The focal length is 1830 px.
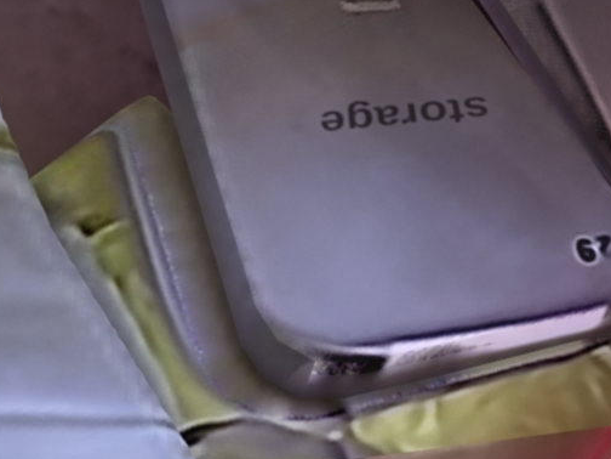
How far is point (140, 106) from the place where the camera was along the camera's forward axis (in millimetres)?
910

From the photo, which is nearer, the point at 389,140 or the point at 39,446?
the point at 39,446

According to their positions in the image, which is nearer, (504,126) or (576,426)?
(576,426)

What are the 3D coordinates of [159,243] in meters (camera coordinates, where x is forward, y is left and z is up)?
(0.854, 0.068, -0.006)

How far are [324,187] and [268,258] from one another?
0.175ft

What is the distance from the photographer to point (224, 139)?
85.9cm

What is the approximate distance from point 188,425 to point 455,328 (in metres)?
0.127

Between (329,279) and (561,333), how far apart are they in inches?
4.57

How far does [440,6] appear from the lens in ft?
3.122

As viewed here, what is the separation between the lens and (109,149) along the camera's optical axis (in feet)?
2.901

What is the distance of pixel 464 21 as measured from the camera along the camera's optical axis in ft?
3.114

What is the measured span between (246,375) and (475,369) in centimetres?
10.8

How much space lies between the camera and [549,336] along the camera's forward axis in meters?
0.849

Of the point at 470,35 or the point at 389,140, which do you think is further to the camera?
the point at 470,35

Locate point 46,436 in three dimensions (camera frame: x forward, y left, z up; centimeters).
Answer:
(77.0, 10.8, -8.6)

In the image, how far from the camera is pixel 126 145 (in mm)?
888

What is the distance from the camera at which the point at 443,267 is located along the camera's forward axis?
33.12 inches
